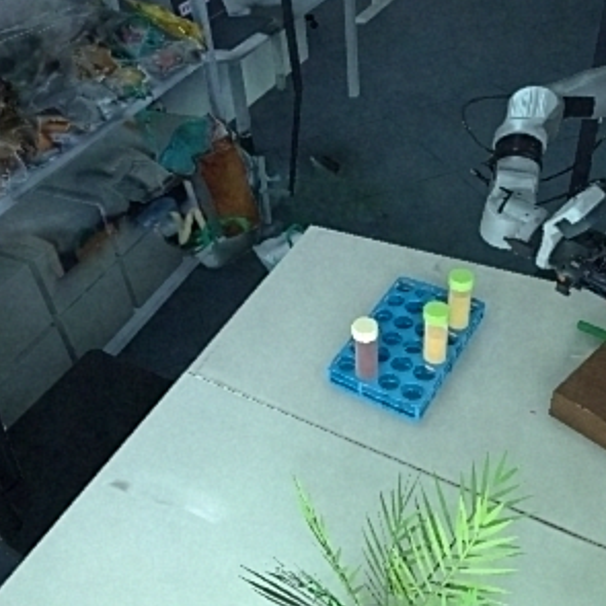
The spot at (588,512) is how far from the camera?

approximately 74.9 cm

Please report the distance between the lens and the spot at (290,362).

approximately 94.0 cm

Camera-to-spot at (520,128) range?

approximately 84.2 cm

At what distance from the camera does the spot at (541,389) appear?

approximately 87.4 cm

